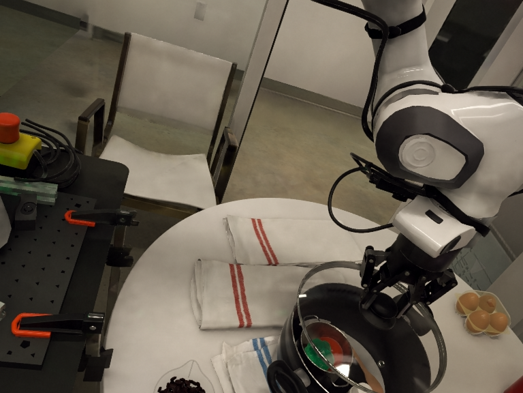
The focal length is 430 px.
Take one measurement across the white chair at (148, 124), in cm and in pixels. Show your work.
Real span ≈ 52.0 cm
Edge pixels: (87, 107), (236, 150)
Apparent span = √((236 − 87)² + (150 − 107)²) = 155 px
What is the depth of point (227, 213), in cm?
100.8
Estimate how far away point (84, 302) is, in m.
0.589
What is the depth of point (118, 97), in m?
1.688
